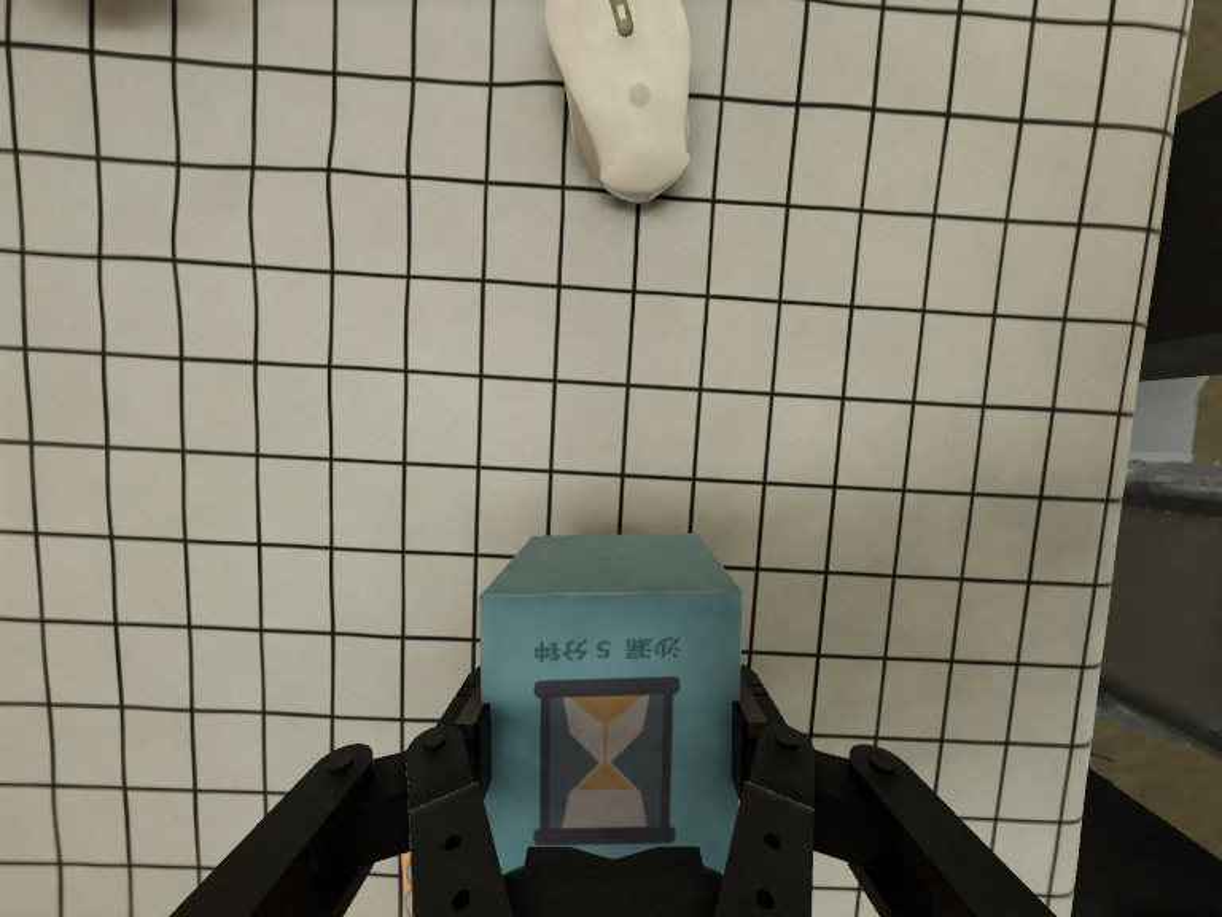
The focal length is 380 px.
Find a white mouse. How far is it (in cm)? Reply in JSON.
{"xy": [630, 48], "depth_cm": 15.6}
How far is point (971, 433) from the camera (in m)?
0.205
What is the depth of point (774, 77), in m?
0.188
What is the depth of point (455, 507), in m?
0.204
